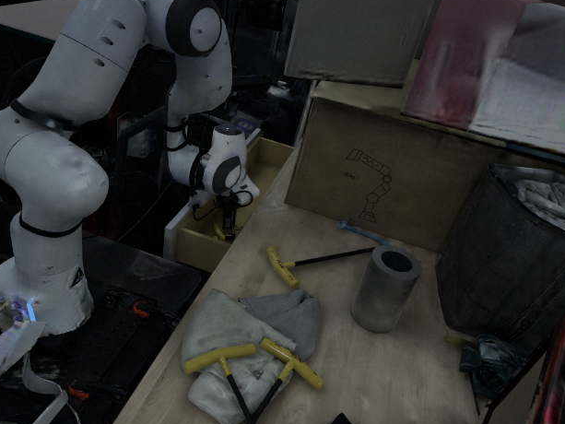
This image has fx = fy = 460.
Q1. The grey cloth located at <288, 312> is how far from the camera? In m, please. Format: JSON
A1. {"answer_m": 0.855}

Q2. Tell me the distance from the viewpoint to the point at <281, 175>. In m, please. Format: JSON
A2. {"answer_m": 1.417}

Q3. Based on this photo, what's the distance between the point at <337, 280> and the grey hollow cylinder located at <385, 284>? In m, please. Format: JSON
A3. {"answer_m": 0.195}

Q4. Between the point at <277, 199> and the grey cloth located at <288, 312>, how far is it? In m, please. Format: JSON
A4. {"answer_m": 0.494}

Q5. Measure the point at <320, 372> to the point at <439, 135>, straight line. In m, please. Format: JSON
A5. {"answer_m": 0.606}

